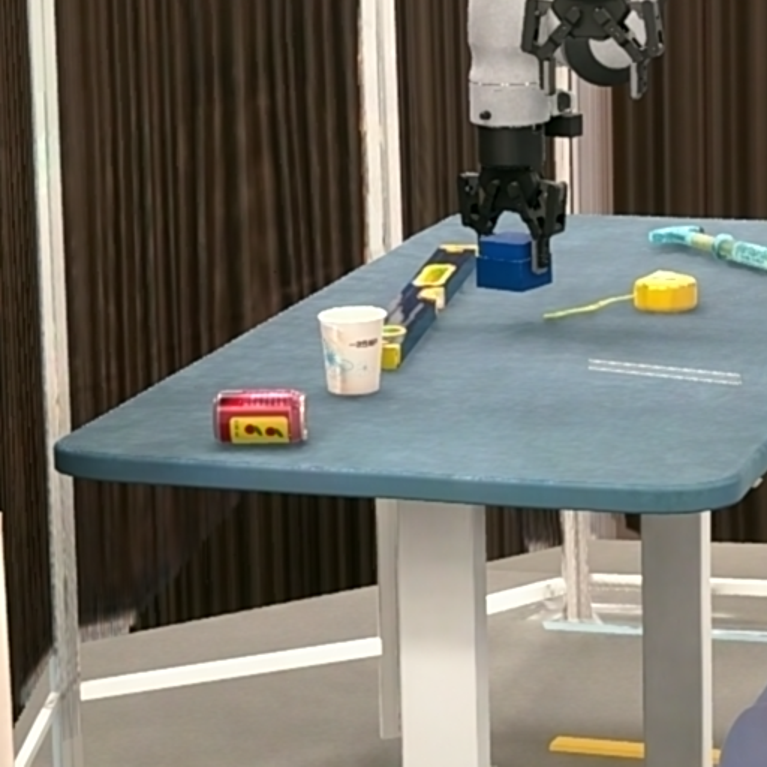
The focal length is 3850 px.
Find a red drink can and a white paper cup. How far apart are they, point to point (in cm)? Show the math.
Red drink can: pixel (280, 411), depth ≈ 376.5 cm
White paper cup: pixel (348, 366), depth ≈ 398.6 cm
Difference across the image ≈ 6.3 cm
Depth difference = 398.6 - 376.5 = 22.1 cm
Total distance = √(difference across the image² + depth difference²) = √(6.3² + 22.1²) = 23.0 cm
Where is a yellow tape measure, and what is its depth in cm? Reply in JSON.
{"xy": [670, 289], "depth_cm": 437.8}
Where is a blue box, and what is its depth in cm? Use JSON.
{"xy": [498, 253], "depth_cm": 428.5}
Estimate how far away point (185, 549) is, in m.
5.02
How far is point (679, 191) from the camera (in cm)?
565.7
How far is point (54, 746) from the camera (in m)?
4.94
